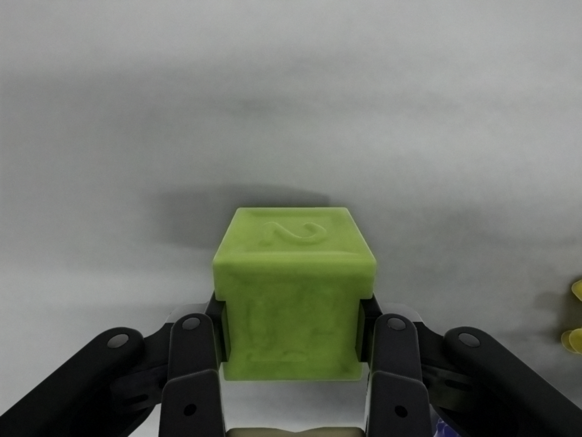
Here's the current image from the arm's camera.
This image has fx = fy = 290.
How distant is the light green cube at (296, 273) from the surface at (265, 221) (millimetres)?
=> 40
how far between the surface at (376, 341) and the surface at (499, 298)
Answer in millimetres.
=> 146
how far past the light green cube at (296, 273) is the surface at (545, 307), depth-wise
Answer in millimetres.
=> 86
